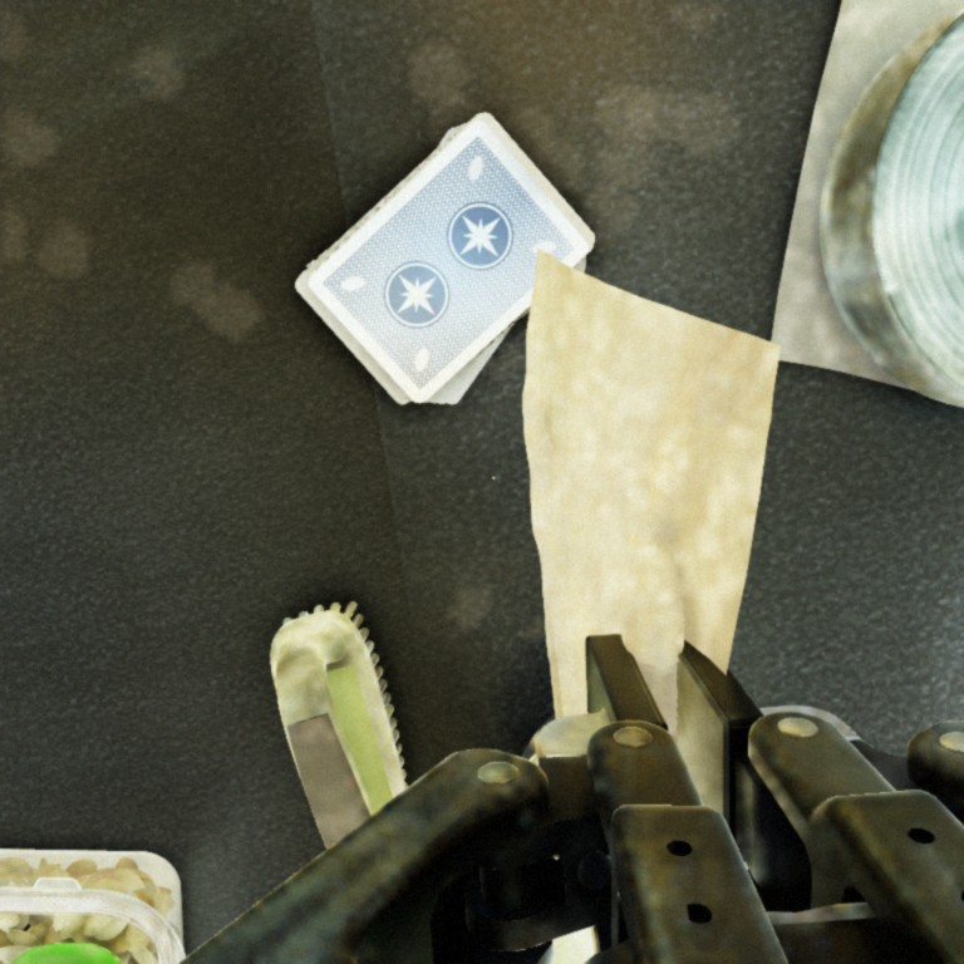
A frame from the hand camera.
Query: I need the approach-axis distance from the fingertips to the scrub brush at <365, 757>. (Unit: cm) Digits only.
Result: 18.4
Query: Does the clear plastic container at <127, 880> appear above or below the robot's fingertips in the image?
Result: below
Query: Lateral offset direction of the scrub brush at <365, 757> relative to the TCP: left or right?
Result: left
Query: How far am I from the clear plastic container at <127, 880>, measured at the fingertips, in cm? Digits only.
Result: 30.0
